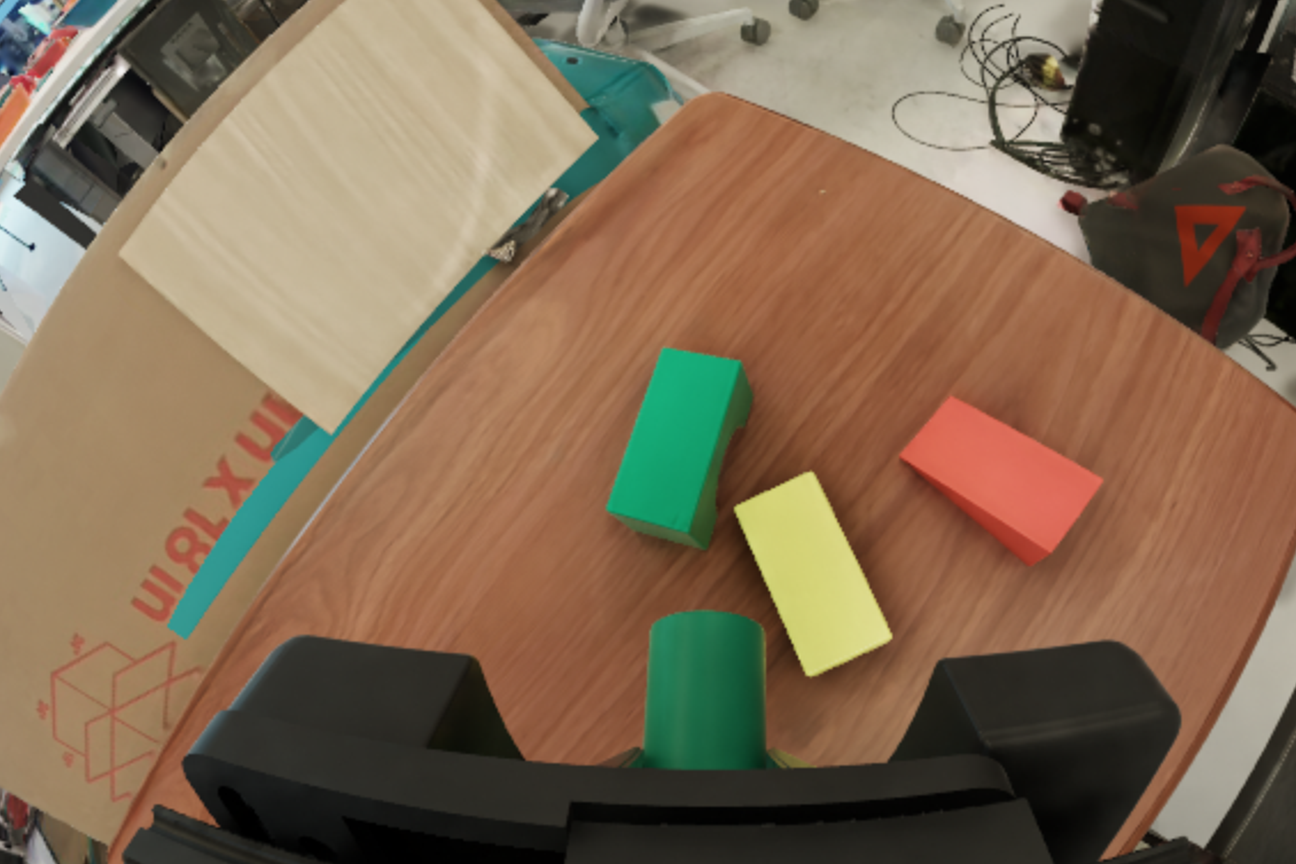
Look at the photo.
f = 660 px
The light wooden board at pixel 372,189 lies at roughly 28.7cm from the camera.
A ruler laid along the yellow rectangular block at pixel 794,537 would read about 6.0cm.
Seen from the camera, the cardboard panel at pixel 129,475 lies at a depth of 25.5cm.
